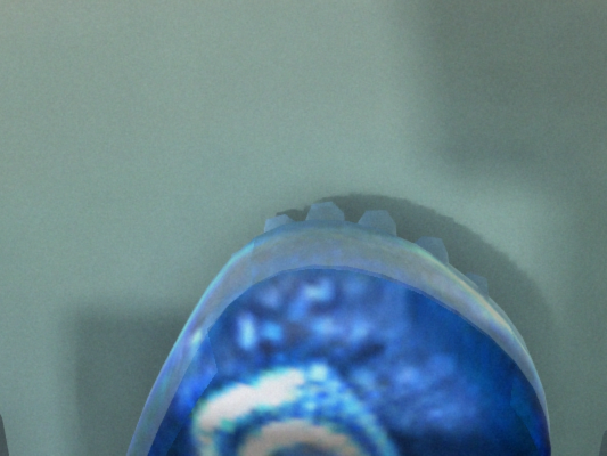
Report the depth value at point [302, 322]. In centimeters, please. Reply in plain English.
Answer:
Roughly 9.1 cm.
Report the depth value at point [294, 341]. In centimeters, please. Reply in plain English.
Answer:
Roughly 9.1 cm.
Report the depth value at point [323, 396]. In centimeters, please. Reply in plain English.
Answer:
Roughly 9.3 cm.
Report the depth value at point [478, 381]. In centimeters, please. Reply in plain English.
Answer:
Roughly 9.3 cm.
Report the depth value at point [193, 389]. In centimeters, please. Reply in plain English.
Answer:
Roughly 9.7 cm.
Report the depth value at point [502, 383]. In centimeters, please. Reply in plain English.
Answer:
Roughly 9.4 cm.
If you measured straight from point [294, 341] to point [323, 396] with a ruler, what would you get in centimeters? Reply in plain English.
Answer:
Estimated: 0.7 cm.
